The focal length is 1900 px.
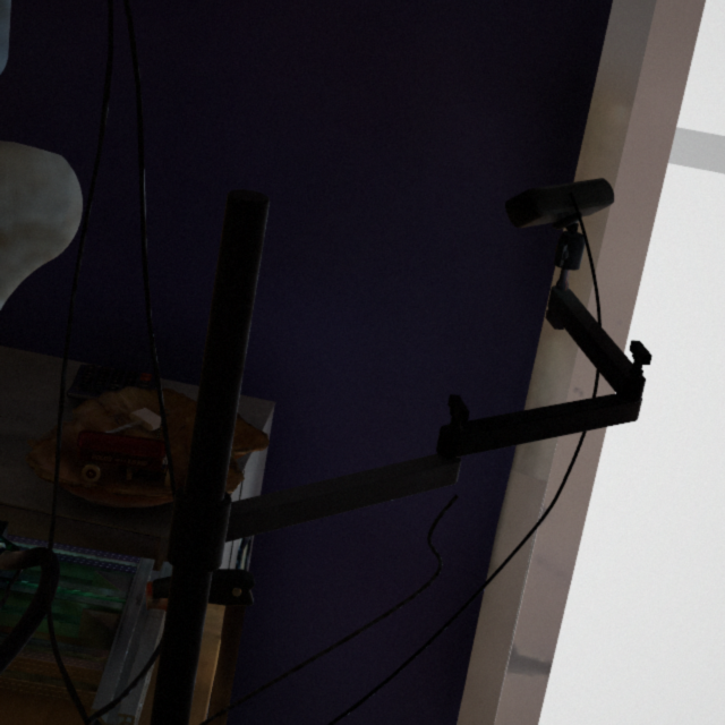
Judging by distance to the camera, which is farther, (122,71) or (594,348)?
(122,71)

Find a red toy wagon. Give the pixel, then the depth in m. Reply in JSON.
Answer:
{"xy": [96, 448], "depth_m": 2.153}

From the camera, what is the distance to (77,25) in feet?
7.780

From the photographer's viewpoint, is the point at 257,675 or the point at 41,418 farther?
the point at 257,675

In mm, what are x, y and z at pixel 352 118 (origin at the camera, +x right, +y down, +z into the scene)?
(-12, -306, 2378)

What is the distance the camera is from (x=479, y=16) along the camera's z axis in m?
2.319

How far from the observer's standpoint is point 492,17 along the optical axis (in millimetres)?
2318

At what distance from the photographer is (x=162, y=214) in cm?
244.5

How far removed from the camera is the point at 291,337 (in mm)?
2485

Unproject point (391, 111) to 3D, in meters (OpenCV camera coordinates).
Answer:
(0.036, -0.313, 2.370)

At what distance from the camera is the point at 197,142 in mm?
2408

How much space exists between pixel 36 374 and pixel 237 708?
0.590 m

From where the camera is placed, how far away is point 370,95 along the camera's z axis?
236.6 cm

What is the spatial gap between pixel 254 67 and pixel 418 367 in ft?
1.456

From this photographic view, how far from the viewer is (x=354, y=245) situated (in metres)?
2.434

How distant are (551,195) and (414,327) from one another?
624mm

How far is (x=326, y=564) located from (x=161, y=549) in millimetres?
555
